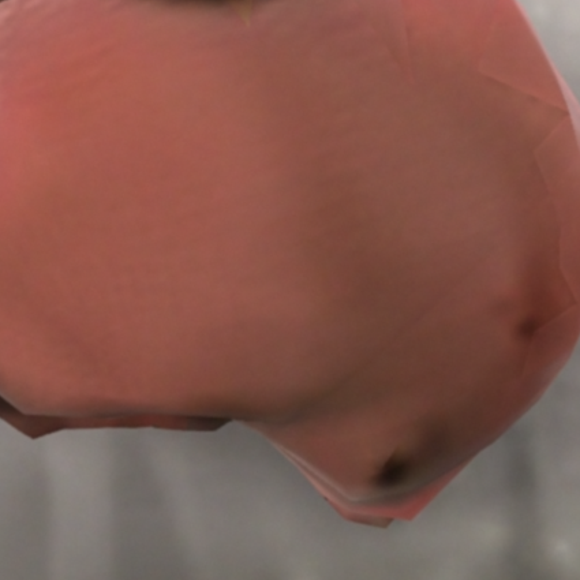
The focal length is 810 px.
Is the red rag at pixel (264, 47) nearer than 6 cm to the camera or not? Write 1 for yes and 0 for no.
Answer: 0
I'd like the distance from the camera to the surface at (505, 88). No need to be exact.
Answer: 8 cm.
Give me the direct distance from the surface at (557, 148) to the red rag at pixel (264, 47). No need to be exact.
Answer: 3 cm.
